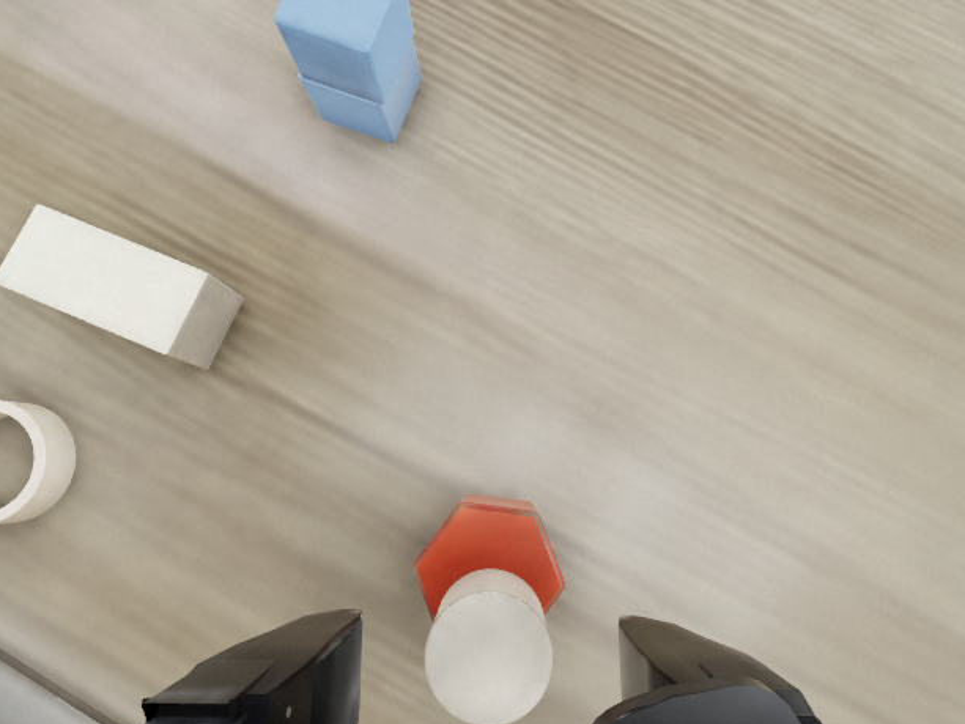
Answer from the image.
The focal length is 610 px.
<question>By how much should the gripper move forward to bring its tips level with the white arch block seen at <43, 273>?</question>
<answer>5.2 cm ahead.</answer>
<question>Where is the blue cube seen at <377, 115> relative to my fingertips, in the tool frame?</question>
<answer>Move the gripper 4.0 cm left, 15.8 cm up and 6.2 cm forward.</answer>
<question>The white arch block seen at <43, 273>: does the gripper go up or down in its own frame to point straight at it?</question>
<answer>It's up.</answer>
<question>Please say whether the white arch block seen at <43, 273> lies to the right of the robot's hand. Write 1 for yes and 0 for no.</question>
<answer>0</answer>
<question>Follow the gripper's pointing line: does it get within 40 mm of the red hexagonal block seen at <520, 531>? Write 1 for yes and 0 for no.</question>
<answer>1</answer>
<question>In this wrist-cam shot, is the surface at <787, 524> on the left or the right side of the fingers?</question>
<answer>Pretty sure it's right.</answer>
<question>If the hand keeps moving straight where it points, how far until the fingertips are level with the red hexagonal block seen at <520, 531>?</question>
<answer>Roughly 4.0 cm ahead of the tips.</answer>
